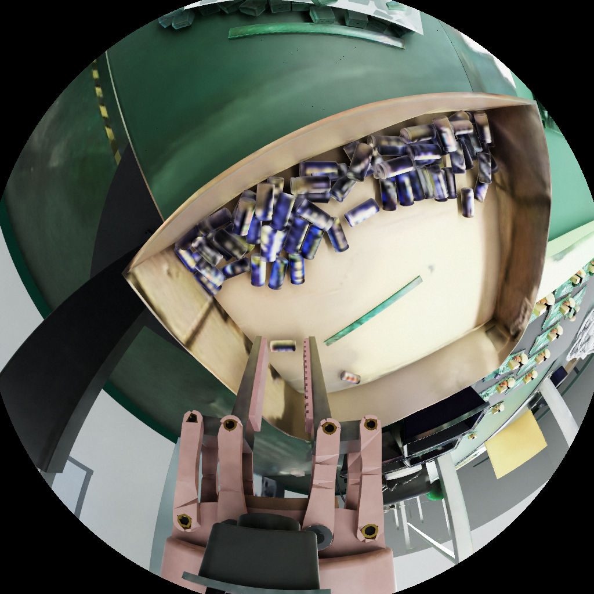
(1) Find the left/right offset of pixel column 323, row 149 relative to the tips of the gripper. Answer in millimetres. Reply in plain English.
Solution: It's 20mm to the right.
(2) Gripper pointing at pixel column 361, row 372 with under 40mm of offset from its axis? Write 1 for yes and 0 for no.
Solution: 0
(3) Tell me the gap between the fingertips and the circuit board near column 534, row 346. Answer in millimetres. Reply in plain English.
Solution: The fingertips are 377mm from the circuit board near column 534, row 346.
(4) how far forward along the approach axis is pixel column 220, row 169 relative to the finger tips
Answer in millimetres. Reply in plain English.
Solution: 17mm more.
